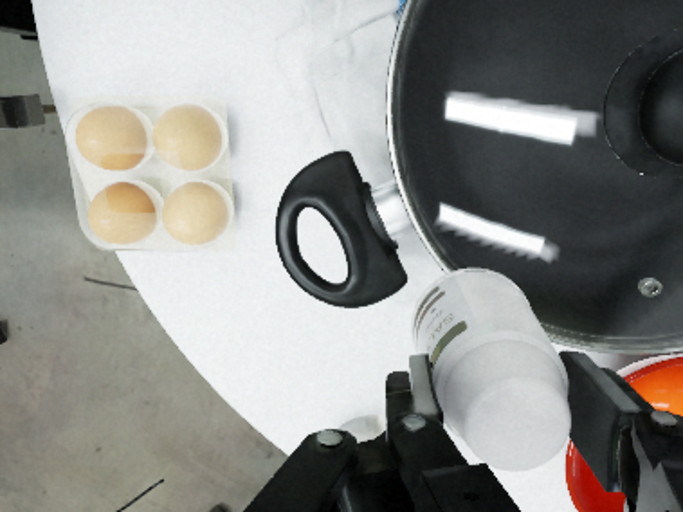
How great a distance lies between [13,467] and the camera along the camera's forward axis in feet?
4.511

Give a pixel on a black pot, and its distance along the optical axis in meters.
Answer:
(377,260), 0.281 meters

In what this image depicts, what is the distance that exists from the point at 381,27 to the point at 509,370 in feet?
0.883

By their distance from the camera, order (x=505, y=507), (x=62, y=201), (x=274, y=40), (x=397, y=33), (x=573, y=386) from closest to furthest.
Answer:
(x=505, y=507)
(x=573, y=386)
(x=397, y=33)
(x=274, y=40)
(x=62, y=201)

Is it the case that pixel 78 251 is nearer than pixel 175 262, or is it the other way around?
pixel 175 262

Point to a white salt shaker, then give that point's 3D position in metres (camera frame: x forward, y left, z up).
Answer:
[523, 374], at (0.133, -0.045, -0.029)

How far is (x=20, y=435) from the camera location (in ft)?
4.411

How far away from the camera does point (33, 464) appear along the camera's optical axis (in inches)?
53.74

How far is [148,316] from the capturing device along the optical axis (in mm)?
1215

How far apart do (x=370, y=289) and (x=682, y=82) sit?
0.163 m

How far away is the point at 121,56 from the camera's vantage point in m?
0.373

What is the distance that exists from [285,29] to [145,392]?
3.633 ft

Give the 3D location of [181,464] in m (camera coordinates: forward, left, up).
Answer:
(1.315, 0.384, -0.503)

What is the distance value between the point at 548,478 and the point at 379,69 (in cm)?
33.7

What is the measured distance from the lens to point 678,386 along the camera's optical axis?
13.35 inches

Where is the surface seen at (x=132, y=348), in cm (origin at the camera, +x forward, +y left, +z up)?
(124.2, 47.1, -21.2)

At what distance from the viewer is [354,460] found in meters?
0.108

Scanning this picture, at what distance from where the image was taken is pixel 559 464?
1.376ft

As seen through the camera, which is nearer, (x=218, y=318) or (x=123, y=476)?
(x=218, y=318)
